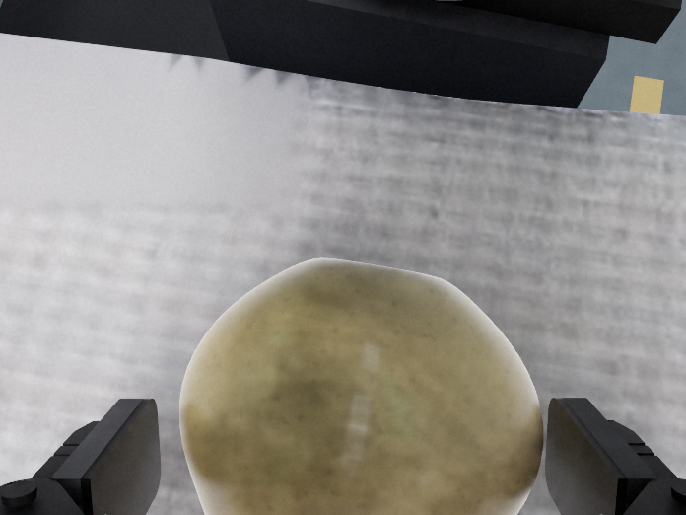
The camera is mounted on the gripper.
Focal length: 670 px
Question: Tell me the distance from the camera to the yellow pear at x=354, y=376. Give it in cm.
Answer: Roughly 11.5 cm

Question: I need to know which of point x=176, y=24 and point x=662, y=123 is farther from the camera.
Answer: Point x=176, y=24

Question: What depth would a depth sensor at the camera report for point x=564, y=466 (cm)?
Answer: Roughly 13.3 cm

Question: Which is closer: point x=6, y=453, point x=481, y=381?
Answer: Point x=481, y=381

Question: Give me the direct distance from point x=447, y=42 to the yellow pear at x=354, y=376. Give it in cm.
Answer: Roughly 15.5 cm

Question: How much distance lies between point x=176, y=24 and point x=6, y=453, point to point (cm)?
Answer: Roughly 81.2 cm

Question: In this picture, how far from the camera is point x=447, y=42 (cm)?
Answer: Roughly 23.2 cm

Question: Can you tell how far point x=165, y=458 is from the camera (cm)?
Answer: Roughly 18.5 cm

